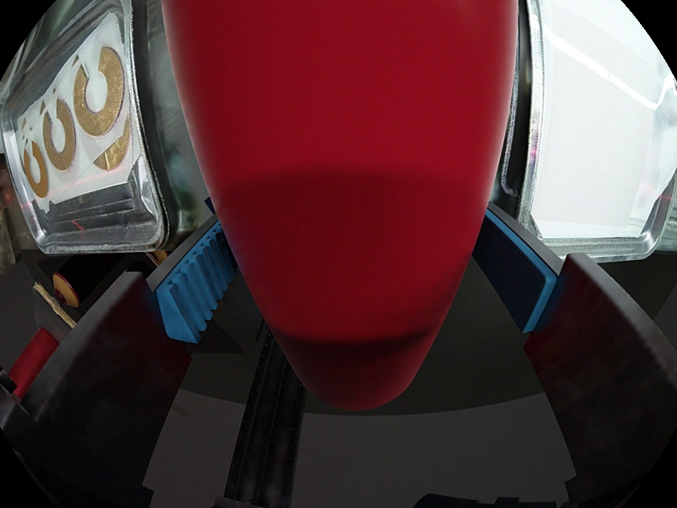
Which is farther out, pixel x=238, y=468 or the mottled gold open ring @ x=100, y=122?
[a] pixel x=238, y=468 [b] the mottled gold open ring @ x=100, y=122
a
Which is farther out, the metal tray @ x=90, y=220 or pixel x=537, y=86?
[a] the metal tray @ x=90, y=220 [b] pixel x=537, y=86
a
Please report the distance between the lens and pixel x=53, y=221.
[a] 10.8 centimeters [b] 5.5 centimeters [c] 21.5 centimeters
c
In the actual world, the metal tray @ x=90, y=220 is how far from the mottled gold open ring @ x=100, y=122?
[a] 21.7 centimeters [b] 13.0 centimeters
b
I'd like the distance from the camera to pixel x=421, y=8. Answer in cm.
1.9 centimeters
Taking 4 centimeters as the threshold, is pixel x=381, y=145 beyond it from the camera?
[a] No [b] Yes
a
